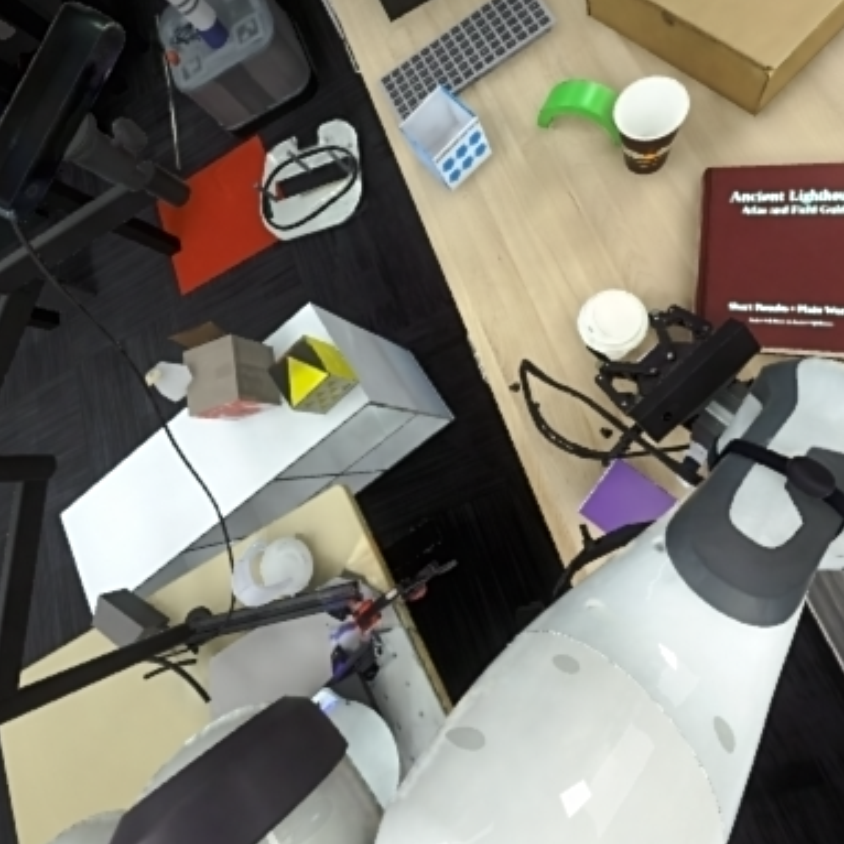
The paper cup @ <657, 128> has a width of 4 inches.
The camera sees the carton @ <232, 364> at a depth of 41 inches.
